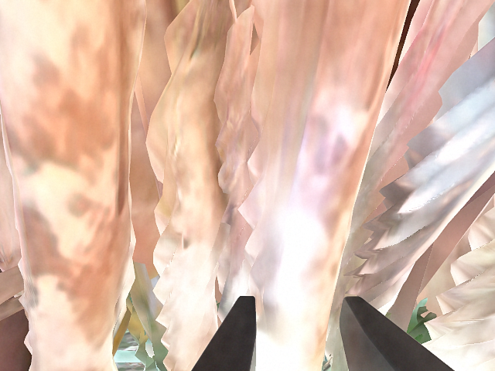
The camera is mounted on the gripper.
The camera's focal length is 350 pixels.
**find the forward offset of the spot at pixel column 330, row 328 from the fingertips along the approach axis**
1.5 cm.

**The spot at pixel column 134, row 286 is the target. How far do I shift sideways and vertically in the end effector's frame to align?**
Left by 6.3 cm; down by 4.4 cm.

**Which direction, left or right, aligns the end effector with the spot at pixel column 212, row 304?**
Left.

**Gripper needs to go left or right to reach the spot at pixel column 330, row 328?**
Right.

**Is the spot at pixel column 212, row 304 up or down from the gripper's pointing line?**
Down.

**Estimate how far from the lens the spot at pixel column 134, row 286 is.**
15.3 cm.

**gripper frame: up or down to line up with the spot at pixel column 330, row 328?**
Down.

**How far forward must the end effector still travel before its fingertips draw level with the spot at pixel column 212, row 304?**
1.0 cm.

